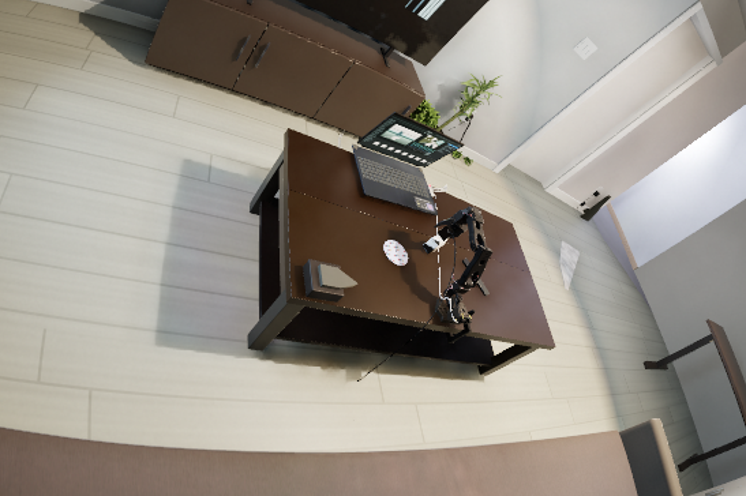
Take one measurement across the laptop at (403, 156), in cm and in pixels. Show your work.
Real size ≈ 31.5 cm
Edges: (386, 201), (417, 121)
Size in pixels = √((417 - 386)² + (201 - 121)²) = 86 px
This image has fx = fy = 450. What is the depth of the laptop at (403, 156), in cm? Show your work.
Distance from the camera = focal length × real size / size in pixels = 450 × 31.5 / 86 = 164.8 cm
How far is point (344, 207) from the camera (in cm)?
143.9
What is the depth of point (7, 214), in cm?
99.7
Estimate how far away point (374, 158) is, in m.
1.659
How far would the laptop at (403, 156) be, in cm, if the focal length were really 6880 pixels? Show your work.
Distance from the camera = focal length × real size / size in pixels = 6880 × 31.5 / 86 = 2520.0 cm
